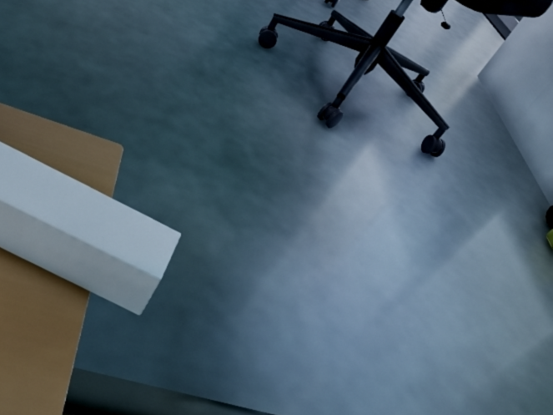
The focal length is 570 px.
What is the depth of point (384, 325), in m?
1.167
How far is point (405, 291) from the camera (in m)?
1.278
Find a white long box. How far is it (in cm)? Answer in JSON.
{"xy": [119, 253], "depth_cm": 30.2}
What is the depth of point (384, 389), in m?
1.040
